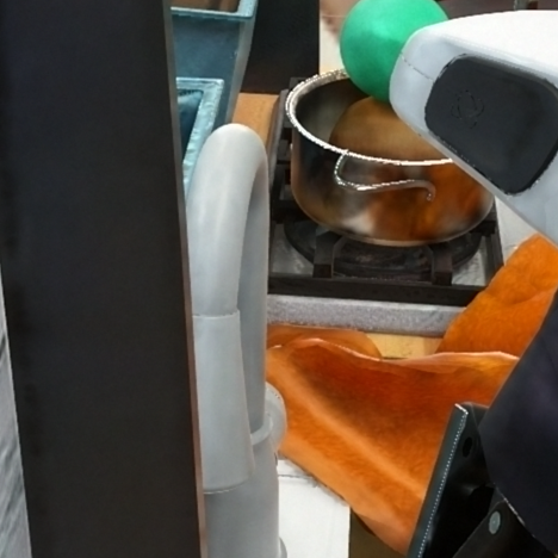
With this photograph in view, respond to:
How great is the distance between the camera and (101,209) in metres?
0.282

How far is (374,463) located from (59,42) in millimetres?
394

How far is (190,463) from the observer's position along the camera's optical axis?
1.041 ft

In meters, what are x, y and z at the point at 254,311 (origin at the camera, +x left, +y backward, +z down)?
(0.009, -0.492, 0.012)

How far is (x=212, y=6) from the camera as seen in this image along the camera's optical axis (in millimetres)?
778

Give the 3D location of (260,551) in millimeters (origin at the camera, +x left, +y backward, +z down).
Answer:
(8, -544, 113)

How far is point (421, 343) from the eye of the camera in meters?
0.715

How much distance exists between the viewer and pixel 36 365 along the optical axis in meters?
0.306

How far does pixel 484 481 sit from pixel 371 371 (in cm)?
27.1

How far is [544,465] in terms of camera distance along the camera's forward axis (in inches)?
10.62

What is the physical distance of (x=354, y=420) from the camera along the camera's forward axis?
2.104 feet

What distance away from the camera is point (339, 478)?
60.9cm

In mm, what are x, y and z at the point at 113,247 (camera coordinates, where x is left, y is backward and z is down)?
(36, -287, -7)

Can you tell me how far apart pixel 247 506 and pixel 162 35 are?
30.3 cm

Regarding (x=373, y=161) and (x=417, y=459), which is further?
(x=373, y=161)

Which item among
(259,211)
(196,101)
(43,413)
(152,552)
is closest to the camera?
(43,413)

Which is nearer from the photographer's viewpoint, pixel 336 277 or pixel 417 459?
pixel 417 459

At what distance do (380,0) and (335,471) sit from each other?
0.255m

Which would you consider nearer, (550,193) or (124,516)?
(550,193)

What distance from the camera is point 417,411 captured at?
634 mm

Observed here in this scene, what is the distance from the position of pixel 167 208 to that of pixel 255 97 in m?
0.719

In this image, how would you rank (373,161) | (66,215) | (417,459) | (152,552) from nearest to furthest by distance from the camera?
(66,215) → (152,552) → (417,459) → (373,161)

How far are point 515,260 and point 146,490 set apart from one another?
42.5cm
